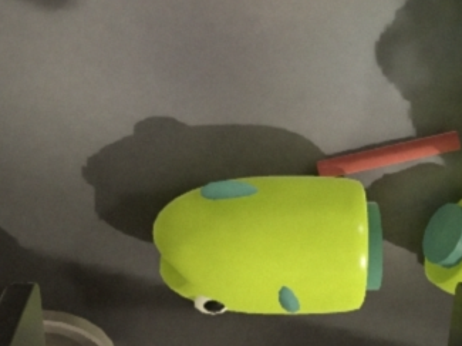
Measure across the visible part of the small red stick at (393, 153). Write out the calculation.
Real size ≈ 4.4 cm
Edge pixels: (318, 170), (459, 139)
Size in the image = √((459 − 318)² + (170 − 139)²) = 144 px
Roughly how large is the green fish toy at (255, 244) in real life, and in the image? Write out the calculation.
Real size ≈ 6.8 cm
Edge pixels: (155, 244), (382, 244)
Size in the image = 382 − 155 = 227 px
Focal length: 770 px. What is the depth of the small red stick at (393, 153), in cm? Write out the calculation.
Depth = focal length × real size / size in the image = 770 × 4.4 / 144 = 23.5 cm
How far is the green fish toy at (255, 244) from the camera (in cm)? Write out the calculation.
Depth = focal length × real size / size in the image = 770 × 6.8 / 227 = 23.1 cm
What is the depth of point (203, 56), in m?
0.228
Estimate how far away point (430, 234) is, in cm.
25.7
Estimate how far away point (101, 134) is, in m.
0.244
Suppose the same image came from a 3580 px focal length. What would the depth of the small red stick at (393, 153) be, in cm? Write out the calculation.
Depth = focal length × real size / size in the image = 3580 × 4.4 / 144 = 109.4 cm
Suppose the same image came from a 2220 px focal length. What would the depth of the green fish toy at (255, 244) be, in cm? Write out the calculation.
Depth = focal length × real size / size in the image = 2220 × 6.8 / 227 = 66.5 cm
